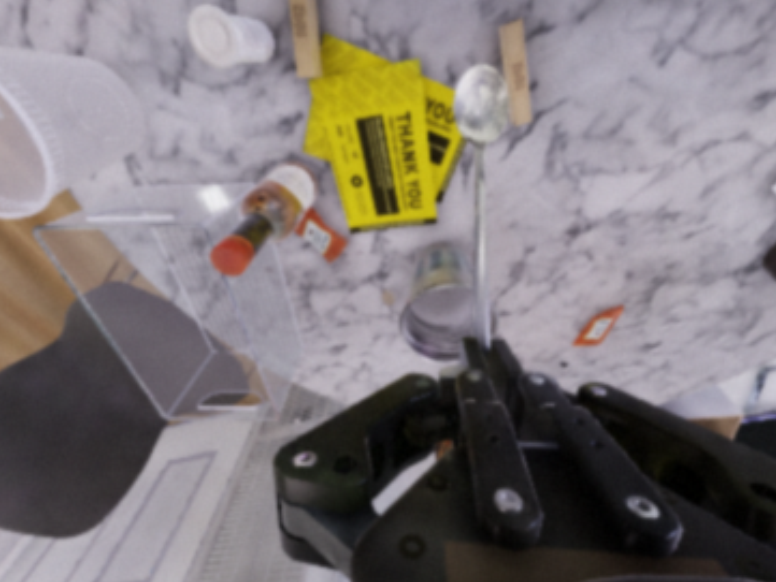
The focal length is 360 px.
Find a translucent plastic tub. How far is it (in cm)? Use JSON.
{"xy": [11, 162], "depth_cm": 30.9}
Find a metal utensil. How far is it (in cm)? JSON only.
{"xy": [473, 125], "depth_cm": 19.5}
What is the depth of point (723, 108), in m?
0.333
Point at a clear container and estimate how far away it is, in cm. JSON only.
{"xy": [233, 348], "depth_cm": 53.7}
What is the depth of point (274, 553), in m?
0.985
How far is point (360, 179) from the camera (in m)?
0.380
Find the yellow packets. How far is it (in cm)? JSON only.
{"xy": [383, 132], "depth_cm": 35.1}
